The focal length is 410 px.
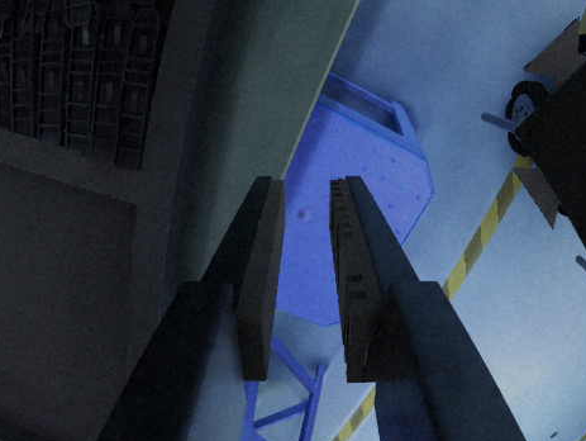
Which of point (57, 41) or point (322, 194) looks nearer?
point (57, 41)

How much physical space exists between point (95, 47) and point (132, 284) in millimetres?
97

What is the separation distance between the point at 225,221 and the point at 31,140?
93 millimetres

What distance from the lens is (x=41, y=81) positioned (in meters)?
0.135

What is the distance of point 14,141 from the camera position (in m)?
0.144

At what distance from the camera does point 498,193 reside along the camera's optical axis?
966 mm

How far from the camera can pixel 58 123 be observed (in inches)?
5.52

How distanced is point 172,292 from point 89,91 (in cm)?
10.0

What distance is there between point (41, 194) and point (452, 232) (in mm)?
992

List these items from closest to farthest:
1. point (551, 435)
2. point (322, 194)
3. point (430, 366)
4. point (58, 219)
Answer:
point (430, 366)
point (58, 219)
point (322, 194)
point (551, 435)

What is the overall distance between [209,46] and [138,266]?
91 millimetres

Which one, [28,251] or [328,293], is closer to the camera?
[28,251]

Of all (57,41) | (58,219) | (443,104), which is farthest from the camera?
(443,104)

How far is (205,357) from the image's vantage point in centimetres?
3.3

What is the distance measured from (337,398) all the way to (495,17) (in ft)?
3.851

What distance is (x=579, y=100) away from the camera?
1.863 ft

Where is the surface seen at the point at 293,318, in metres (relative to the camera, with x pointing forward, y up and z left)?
(1.121, -0.270, 0.000)

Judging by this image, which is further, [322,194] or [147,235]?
[322,194]

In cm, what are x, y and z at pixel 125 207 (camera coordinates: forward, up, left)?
(17.5, 0.6, 7.4)

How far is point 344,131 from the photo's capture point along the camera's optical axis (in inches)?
18.83

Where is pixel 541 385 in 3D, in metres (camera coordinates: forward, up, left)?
(1.214, -0.580, -0.888)

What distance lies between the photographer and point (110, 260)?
0.606ft

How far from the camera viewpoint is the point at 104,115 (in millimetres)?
141
